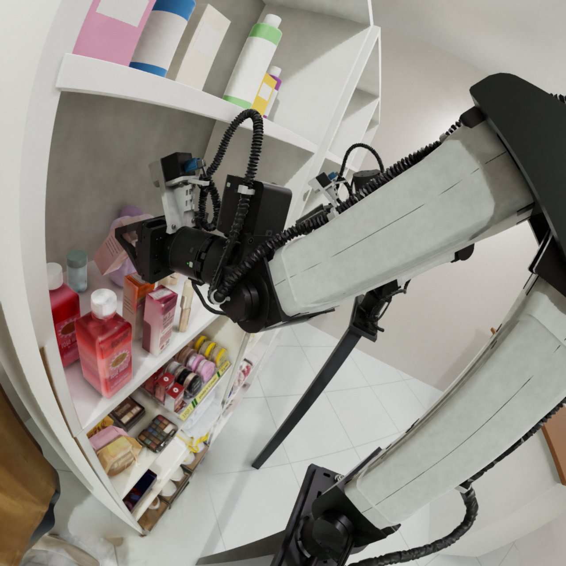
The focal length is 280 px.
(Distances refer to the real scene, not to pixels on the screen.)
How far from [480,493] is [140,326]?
176.0cm

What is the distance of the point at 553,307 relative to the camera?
80mm

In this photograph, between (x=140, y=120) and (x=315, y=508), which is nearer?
(x=315, y=508)

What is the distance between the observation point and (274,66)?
488mm

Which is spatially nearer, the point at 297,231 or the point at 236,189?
the point at 297,231

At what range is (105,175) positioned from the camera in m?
0.45

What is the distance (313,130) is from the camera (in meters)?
0.61

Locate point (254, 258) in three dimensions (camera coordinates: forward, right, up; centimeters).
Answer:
(21.2, -2.2, 1.9)

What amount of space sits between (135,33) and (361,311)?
75.2 cm

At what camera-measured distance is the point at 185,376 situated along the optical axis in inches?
28.80

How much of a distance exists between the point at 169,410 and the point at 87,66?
0.78 metres

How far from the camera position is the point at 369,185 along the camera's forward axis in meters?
0.18

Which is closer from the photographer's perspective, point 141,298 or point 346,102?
point 141,298

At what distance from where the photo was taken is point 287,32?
0.53 metres

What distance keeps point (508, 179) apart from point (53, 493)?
0.70 meters

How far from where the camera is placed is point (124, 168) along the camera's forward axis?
48.3cm

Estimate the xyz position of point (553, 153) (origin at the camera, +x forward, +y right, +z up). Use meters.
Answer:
(0.066, 0.108, 0.052)

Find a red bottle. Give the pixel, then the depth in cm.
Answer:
(100, 364), 26.3 cm
